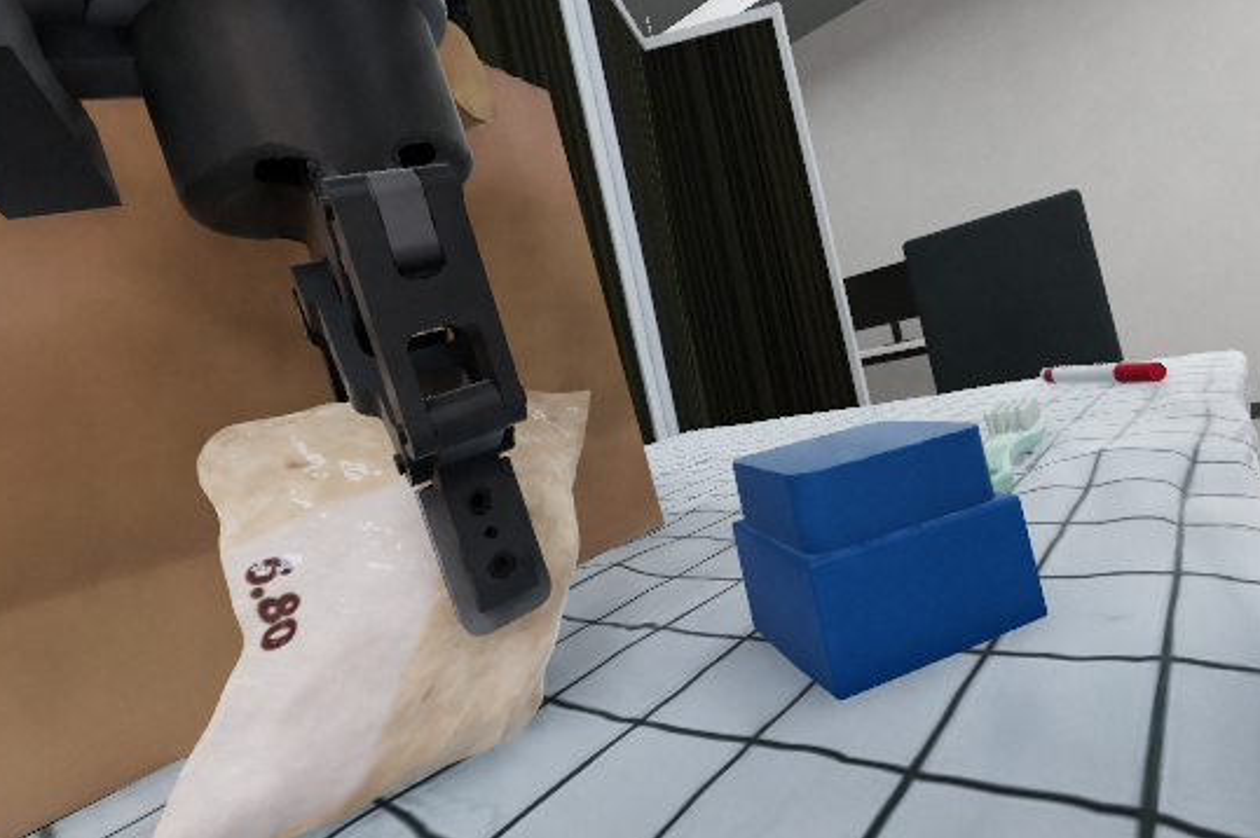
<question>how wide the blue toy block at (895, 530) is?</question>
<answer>About 84 millimeters.</answer>
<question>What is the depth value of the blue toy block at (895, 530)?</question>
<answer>About 162 millimeters.</answer>
